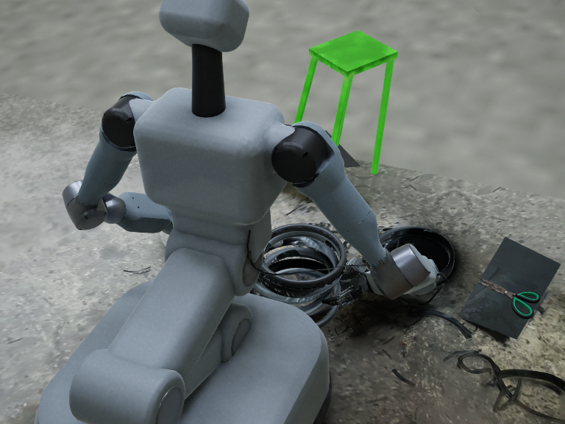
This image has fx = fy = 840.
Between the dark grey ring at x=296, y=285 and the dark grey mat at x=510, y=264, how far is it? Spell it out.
Two feet.
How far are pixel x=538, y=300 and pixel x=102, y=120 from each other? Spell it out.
Four feet.
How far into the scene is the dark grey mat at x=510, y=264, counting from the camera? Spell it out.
Eight feet.
